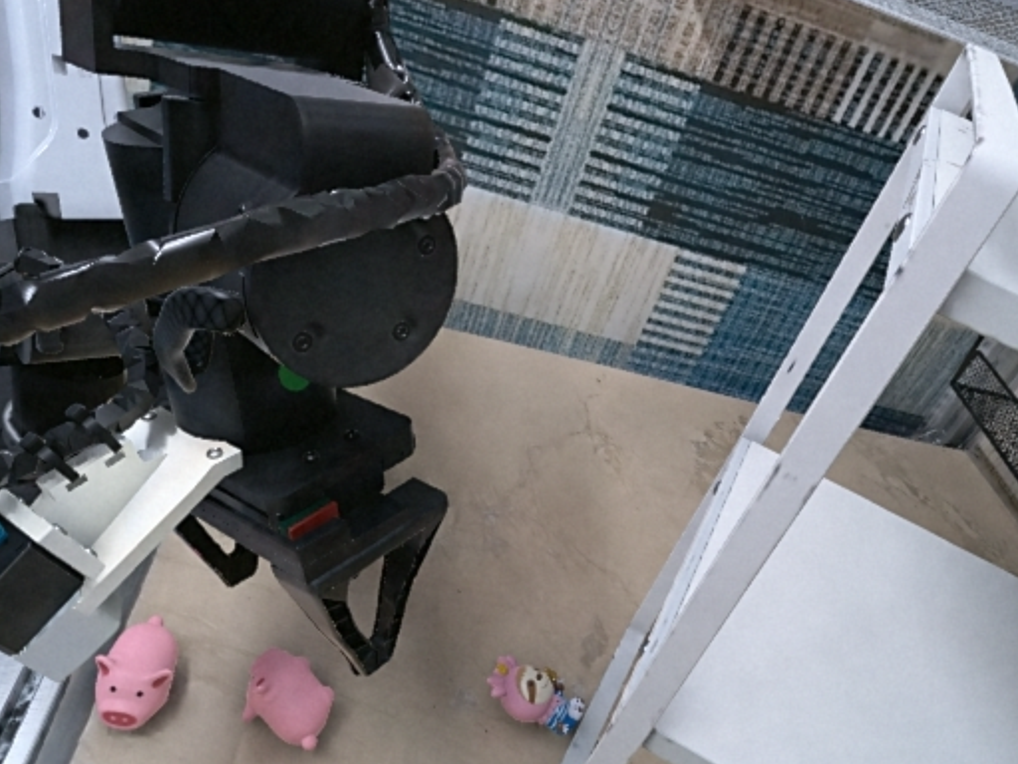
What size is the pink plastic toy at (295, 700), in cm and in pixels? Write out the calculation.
Real span ≈ 4.0 cm
Endpoints: (248, 682), (327, 712)
Apparent span = √((327 - 248)² + (712 - 682)²) = 85 px
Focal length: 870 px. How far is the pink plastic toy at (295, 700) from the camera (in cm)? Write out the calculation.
Distance = focal length × real span / apparent span = 870 × 4.0 / 85 = 40.9 cm
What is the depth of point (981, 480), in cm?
82.9
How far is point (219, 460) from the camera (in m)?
0.285
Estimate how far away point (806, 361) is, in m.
0.412
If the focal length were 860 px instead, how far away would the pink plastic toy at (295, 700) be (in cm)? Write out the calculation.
Distance = focal length × real span / apparent span = 860 × 4.0 / 85 = 40.5 cm
